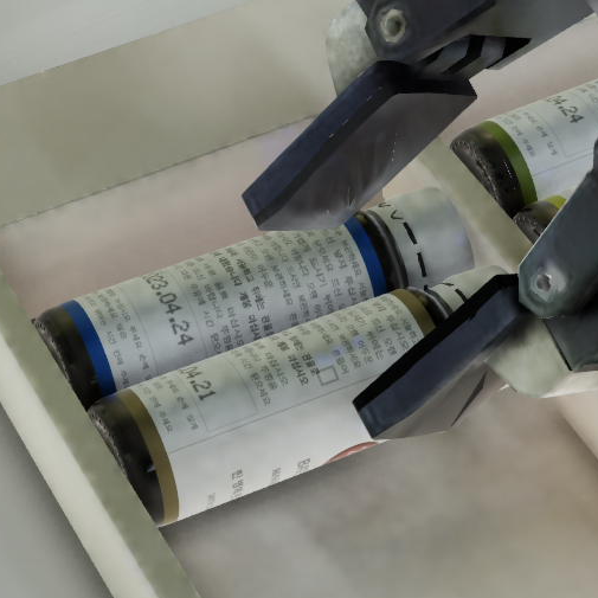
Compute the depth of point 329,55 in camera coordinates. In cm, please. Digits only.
41.6

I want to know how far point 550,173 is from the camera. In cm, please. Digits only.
48.3

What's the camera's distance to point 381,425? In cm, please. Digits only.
40.8

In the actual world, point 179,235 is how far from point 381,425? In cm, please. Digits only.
9.7

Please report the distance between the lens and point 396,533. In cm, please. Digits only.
45.0

